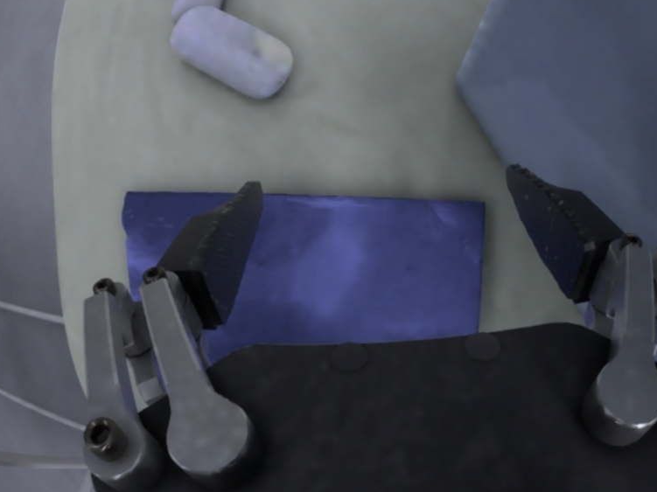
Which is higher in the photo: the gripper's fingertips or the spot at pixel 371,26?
the spot at pixel 371,26

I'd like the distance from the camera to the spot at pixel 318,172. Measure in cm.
about 26.1 centimeters

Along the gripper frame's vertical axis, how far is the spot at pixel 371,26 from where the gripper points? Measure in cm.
up: 5.6 centimeters

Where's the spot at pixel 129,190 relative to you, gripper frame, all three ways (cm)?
left: 20.3 centimeters, down: 5.9 centimeters and forward: 11.0 centimeters

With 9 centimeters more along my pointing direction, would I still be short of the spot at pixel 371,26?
yes

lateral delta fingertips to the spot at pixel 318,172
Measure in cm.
left: 3.8 centimeters

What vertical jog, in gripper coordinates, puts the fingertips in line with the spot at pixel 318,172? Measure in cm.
down: 4.7 centimeters

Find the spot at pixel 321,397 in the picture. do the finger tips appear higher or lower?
higher

